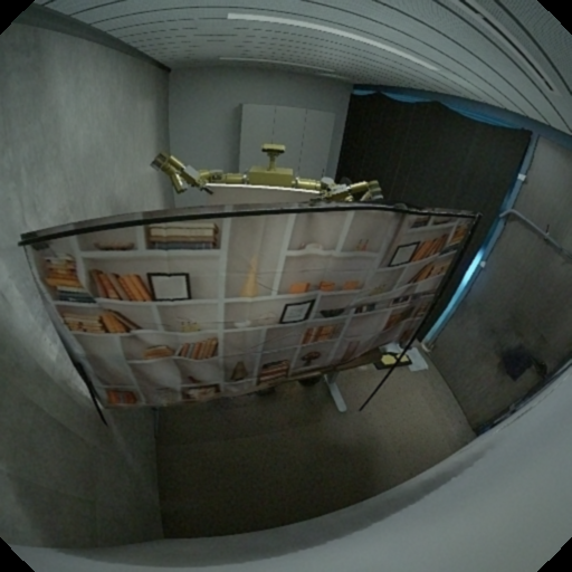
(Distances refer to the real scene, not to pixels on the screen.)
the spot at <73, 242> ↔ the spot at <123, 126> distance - 1.5 m
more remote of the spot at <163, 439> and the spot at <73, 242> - The spot at <163, 439>
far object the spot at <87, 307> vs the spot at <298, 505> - The spot at <298, 505>
